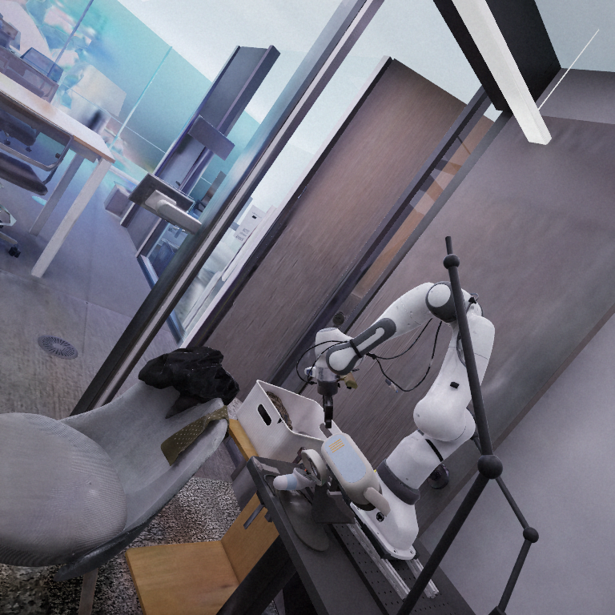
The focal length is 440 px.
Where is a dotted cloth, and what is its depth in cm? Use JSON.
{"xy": [185, 435], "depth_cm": 131.3}
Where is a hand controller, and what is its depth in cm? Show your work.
Location: (299, 474)
Edge pixels: (290, 490), (321, 458)
Size in pixels = sqrt((321 - 290)^2 + (490 - 458)^2) = 45 px
Real size: about 10.7 cm
Distance = focal length * real size / size in pixels = 440 * 10.7 / 45 = 104.6 cm
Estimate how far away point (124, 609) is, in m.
1.486
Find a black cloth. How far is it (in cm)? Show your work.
Location: (203, 385)
Edge pixels: (181, 348), (193, 405)
Size in pixels = sqrt((193 - 181)^2 + (405 - 348)^2) = 58 px
Real size: about 18.7 cm
Distance = focal length * real size / size in pixels = 440 * 18.7 / 58 = 141.9 cm
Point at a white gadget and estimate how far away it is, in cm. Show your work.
Location: (365, 482)
Edge pixels: (342, 486), (372, 467)
Size in pixels = sqrt((372 - 342)^2 + (486 - 467)^2) = 36 px
Real size: about 8.0 cm
Distance = focal length * real size / size in pixels = 440 * 8.0 / 36 = 97.8 cm
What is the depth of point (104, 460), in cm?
133.5
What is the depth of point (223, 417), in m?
1.267
